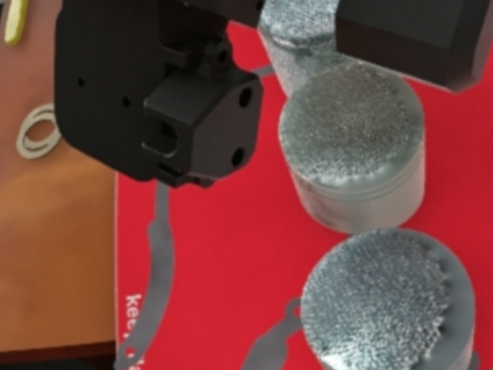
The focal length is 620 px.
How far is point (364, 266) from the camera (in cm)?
20.3
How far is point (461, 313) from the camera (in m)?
0.188
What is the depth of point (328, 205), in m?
0.238
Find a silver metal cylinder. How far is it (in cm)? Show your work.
Pixel: (382, 334)
Edges: (321, 364), (468, 276)
Apparent size = sqrt((468 - 321)^2 + (364 - 276)^2) = 171 px
Physical size ≈ 5.6 cm
Depth = focal length * physical size / apparent size = 620 * 5.6 / 171 = 20.3 cm
